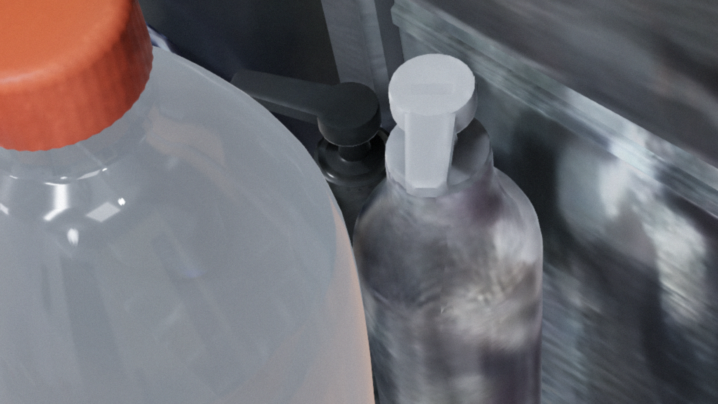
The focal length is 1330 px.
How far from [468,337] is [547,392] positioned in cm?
22.7

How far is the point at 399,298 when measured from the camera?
365mm

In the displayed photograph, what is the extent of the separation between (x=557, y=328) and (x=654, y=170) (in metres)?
0.152

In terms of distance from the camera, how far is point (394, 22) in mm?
444

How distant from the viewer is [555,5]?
35.0cm

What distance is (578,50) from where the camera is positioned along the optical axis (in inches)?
14.06

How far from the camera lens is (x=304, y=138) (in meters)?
0.660

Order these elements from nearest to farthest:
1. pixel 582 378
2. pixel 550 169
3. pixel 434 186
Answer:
1. pixel 434 186
2. pixel 550 169
3. pixel 582 378

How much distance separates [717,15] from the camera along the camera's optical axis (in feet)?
1.004

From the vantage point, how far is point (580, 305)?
0.501m

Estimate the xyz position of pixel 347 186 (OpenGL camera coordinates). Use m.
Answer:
(-0.004, 0.005, -0.422)

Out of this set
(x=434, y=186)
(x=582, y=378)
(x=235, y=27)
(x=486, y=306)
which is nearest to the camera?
(x=434, y=186)

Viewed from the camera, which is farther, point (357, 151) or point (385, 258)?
point (357, 151)

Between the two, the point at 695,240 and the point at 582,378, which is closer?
the point at 695,240

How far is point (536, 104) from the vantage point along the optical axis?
1.360ft

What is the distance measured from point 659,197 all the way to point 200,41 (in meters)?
0.336

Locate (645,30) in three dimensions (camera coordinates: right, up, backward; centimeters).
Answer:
(7.1, 4.3, -33.0)

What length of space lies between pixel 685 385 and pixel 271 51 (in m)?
0.253

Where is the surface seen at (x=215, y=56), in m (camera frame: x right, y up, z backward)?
(-0.073, 0.075, -0.680)

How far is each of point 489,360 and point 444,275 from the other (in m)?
0.040

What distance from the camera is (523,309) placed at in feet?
1.237
